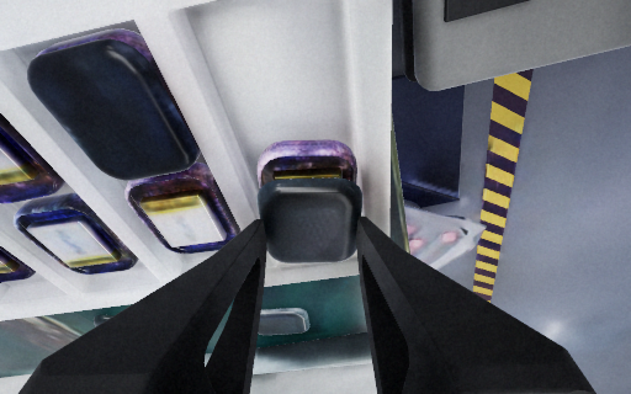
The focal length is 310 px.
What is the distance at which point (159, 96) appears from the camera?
0.094m

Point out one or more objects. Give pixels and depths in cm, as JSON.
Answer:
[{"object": "black cover", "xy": [323, 209], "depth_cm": 11.0}]

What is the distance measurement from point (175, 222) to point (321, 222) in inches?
2.54

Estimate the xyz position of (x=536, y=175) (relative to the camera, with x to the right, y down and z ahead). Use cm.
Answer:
(71.8, -7.0, 100.7)

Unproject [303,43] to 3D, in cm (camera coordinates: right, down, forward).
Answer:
(-0.4, -4.8, 9.7)

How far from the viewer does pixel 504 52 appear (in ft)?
1.850

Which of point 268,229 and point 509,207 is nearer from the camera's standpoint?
point 268,229

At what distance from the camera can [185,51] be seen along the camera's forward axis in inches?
3.48

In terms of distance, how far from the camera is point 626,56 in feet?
2.490

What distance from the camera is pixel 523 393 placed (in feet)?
0.133

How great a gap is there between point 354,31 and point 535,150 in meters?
1.084

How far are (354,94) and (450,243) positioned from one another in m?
0.944

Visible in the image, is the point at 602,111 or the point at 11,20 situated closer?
the point at 11,20

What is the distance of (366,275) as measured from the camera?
0.106m

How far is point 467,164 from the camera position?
3.185 feet

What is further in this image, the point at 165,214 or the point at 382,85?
the point at 165,214

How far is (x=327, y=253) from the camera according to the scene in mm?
127

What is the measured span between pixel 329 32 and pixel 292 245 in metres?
0.076
